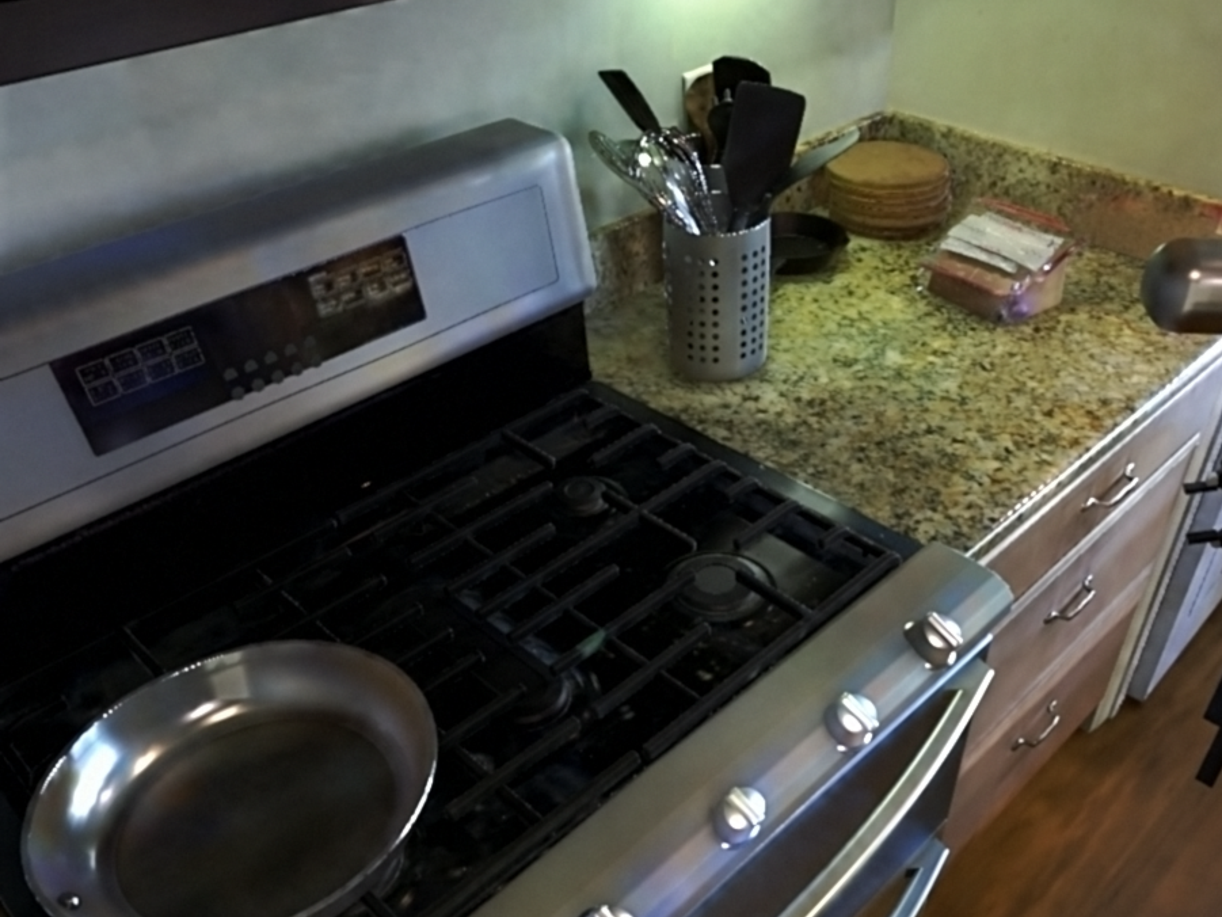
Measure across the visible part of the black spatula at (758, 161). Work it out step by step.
Real size ≈ 7.5 cm
Edge pixels: (724, 154), (790, 168)
Apparent size = √((790 − 724)² + (168 − 154)²) = 67 px
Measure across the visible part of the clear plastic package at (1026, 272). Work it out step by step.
Real size ≈ 21.2 cm
Edge pixels: (933, 244), (1088, 292)
Apparent size = √((1088 − 933)² + (292 − 244)²) = 162 px
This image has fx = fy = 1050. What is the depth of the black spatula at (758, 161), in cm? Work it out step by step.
Depth = focal length × real size ÷ apparent size = 1050 × 7.5 ÷ 67 = 117.5 cm
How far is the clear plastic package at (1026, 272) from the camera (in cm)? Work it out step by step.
Depth = focal length × real size ÷ apparent size = 1050 × 21.2 ÷ 162 = 137.4 cm
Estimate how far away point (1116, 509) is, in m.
1.389
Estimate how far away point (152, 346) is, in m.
0.849
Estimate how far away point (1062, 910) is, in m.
1.738
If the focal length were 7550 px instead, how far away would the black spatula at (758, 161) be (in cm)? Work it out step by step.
Depth = focal length × real size ÷ apparent size = 7550 × 7.5 ÷ 67 = 845.1 cm
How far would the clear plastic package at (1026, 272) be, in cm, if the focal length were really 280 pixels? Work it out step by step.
Depth = focal length × real size ÷ apparent size = 280 × 21.2 ÷ 162 = 36.6 cm
